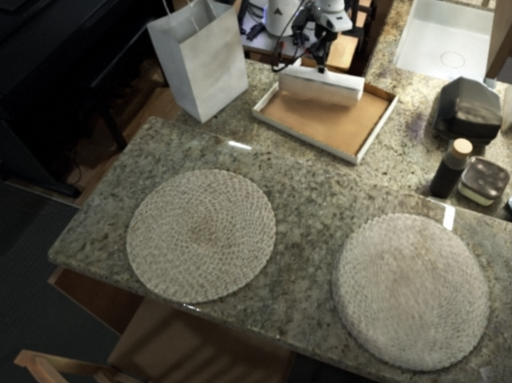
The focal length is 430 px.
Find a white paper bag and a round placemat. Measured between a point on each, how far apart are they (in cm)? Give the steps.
White paper bag: pixel (216, 65), depth ≈ 136.6 cm
Round placemat: pixel (434, 317), depth ≈ 101.0 cm
Difference across the image ≈ 90.5 cm
Depth difference = 136.6 − 101.0 = 35.6 cm
Distance = √(difference across the image² + depth difference²) = √(90.5² + 35.6²) = 97.3 cm
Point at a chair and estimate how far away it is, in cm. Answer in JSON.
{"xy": [179, 353], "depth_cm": 122.3}
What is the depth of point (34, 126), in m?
2.297
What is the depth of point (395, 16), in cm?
188.1
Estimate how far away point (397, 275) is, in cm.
106.5
